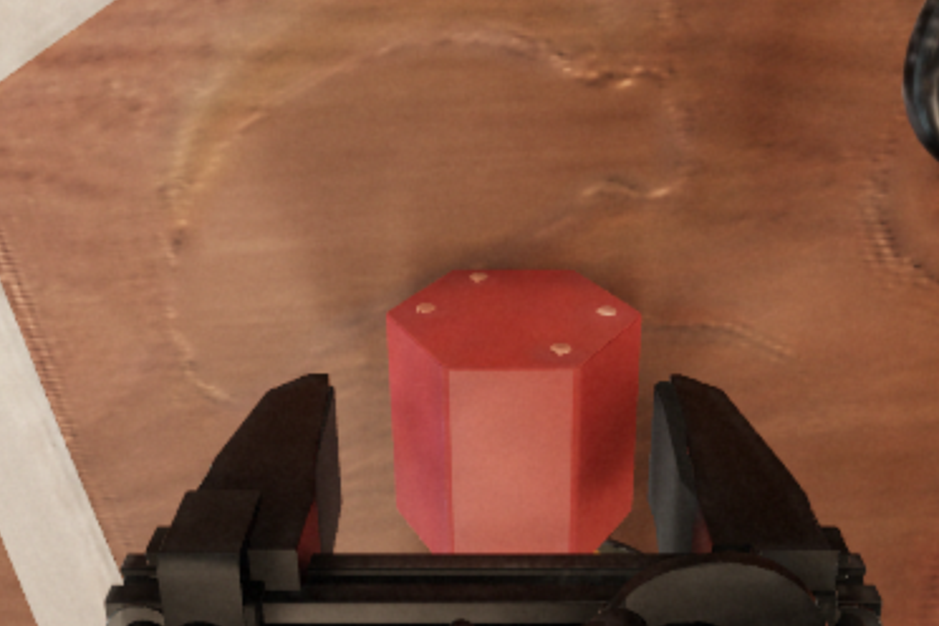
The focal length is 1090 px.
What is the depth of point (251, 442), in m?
0.16
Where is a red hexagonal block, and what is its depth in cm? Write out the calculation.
Location: (498, 470)
Edge pixels: (391, 411), (636, 411)
Apparent size = 636 - 391 = 245 px
Actual size ≈ 4.2 cm
Distance = focal length * actual size / apparent size = 1090 * 4.2 / 245 = 18.7 cm
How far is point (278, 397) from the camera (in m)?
0.17
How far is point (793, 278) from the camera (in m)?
0.20
